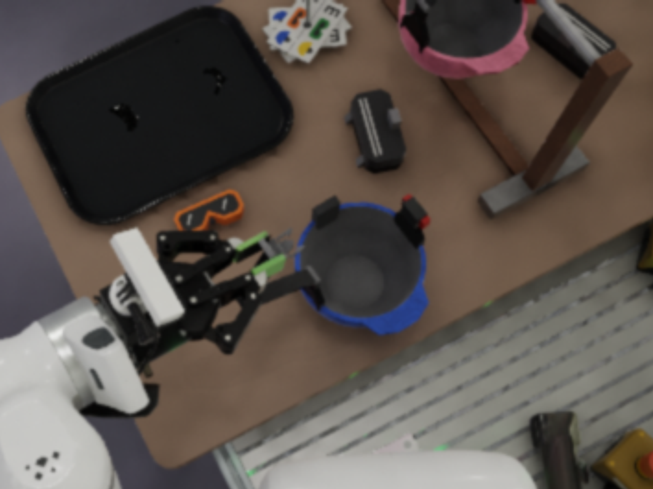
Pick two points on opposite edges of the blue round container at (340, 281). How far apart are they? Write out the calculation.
True size ≈ 15.6 cm
Edges: (339, 324), (342, 204)
Apparent size = √((342 − 339)² + (324 − 204)²) = 120 px
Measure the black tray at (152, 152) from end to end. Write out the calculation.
True size ≈ 34.8 cm
Edges: (49, 165), (265, 61)
Apparent size = √((265 − 49)² + (165 − 61)²) = 240 px
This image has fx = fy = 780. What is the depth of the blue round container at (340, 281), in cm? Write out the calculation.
Depth = focal length × true size ÷ apparent size = 780 × 15.6 ÷ 120 = 101.4 cm
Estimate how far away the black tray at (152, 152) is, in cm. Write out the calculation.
Depth = focal length × true size ÷ apparent size = 780 × 34.8 ÷ 240 = 113.1 cm
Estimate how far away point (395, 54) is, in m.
1.143
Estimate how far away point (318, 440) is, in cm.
109.4
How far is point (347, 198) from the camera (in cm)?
107.5
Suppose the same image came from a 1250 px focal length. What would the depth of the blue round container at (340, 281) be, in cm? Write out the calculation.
Depth = focal length × true size ÷ apparent size = 1250 × 15.6 ÷ 120 = 162.5 cm
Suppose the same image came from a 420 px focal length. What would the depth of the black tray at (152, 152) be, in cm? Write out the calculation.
Depth = focal length × true size ÷ apparent size = 420 × 34.8 ÷ 240 = 60.9 cm
